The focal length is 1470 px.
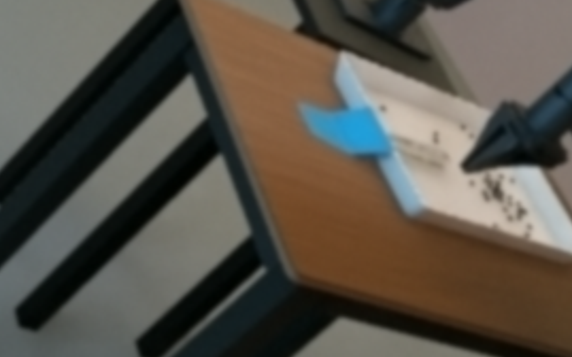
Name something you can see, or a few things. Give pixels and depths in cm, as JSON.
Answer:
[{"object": "silver grey aluminium bar", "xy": [417, 156], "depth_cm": 191.0}, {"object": "blue strip", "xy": [366, 139], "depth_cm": 180.7}]

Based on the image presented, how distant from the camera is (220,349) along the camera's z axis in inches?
62.66

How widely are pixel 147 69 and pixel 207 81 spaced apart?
10.7cm

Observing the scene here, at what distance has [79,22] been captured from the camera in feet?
10.364

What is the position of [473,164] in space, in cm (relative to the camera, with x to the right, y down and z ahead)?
(23.6, -1.7, 186.6)

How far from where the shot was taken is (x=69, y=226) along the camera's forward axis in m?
2.626

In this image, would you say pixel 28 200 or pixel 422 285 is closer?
pixel 422 285

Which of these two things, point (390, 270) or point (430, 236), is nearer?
point (390, 270)

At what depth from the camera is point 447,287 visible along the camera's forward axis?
5.688ft

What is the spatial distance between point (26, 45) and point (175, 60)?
1.205m

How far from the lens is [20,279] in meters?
2.425

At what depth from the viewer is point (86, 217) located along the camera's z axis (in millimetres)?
2683

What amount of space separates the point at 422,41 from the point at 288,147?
61.4 centimetres

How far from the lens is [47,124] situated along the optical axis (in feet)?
7.999

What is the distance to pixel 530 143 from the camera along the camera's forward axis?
71.74 inches

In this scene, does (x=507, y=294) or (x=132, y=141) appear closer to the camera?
(x=507, y=294)

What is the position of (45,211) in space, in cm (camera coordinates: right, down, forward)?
(-32.0, 4.4, 194.3)

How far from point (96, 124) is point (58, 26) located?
126.2cm
